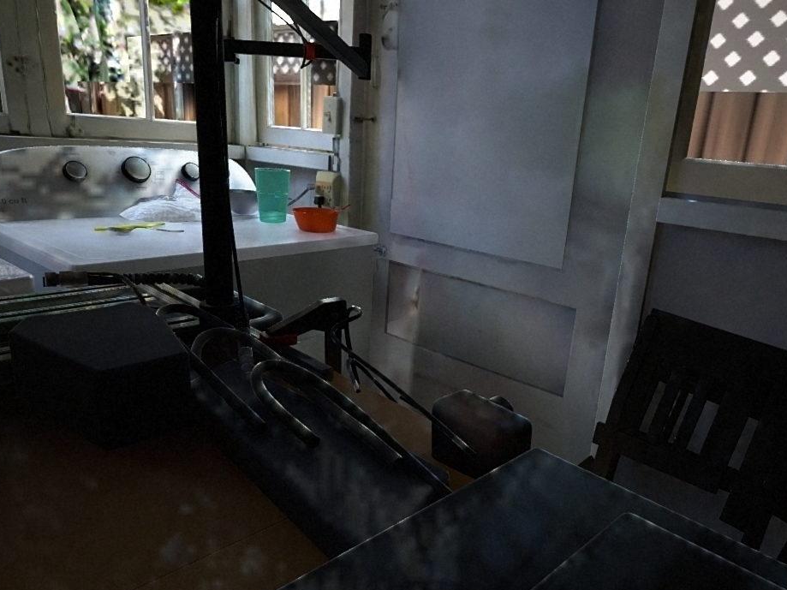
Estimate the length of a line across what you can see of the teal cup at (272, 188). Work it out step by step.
True span ≈ 14.3 cm
Opposite edges: (272, 168), (272, 223)
Span in the image = 223 - 168 = 55 px
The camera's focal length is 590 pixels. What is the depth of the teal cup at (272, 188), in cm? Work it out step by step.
Depth = focal length · true span / span in the image = 590 · 14.3 / 55 = 153.4 cm
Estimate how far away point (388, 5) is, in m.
1.643
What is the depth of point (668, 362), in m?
1.303
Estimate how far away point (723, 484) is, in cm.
124.2
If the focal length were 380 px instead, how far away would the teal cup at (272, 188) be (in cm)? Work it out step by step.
Depth = focal length · true span / span in the image = 380 · 14.3 / 55 = 98.8 cm
